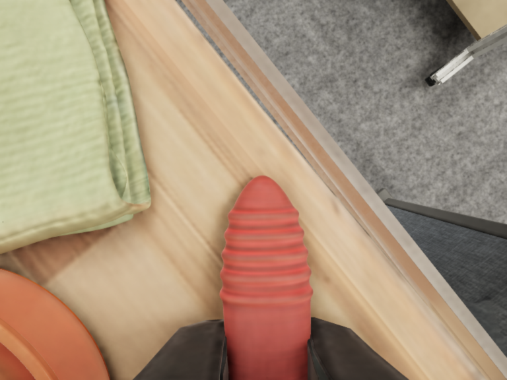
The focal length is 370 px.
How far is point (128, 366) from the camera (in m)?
0.10
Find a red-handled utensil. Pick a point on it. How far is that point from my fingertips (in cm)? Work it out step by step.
Where the fingertips would meet: at (266, 354), depth ≈ 9.8 cm
Red-handled utensil: at (258, 272), depth ≈ 8.4 cm
Ahead = object depth - fingertip depth = 8.4 - 9.8 = -1.4 cm
Right of the fingertips ≈ -0.2 cm
Down from the fingertips ≈ -2.5 cm
Total distance = sqrt(ahead^2 + right^2 + down^2) = sqrt((-1.4)^2 + (-0.2)^2 + (-2.5)^2) = 2.9 cm
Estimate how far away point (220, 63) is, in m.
0.10
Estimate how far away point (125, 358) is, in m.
0.10
